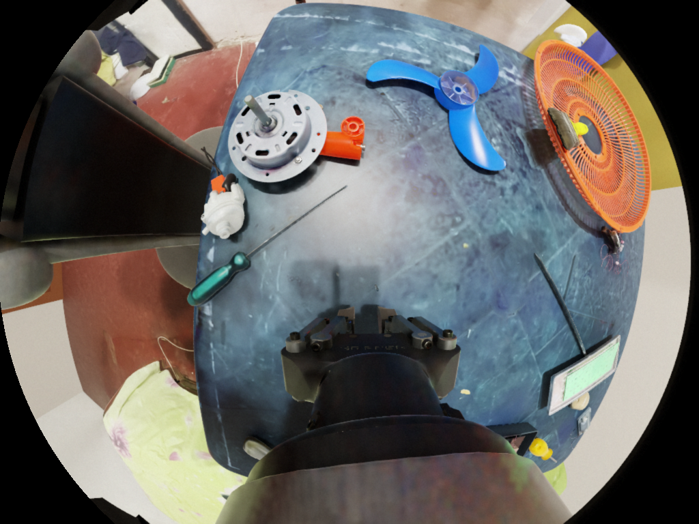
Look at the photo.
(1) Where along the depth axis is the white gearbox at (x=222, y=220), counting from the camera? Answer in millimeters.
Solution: 203 mm.
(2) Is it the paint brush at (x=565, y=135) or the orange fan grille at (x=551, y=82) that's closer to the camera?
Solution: The paint brush is closer.
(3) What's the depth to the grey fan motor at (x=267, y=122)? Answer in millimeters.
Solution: The camera is 166 mm from the grey fan motor at (x=267, y=122).
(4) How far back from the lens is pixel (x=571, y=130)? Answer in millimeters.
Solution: It's 169 mm away.
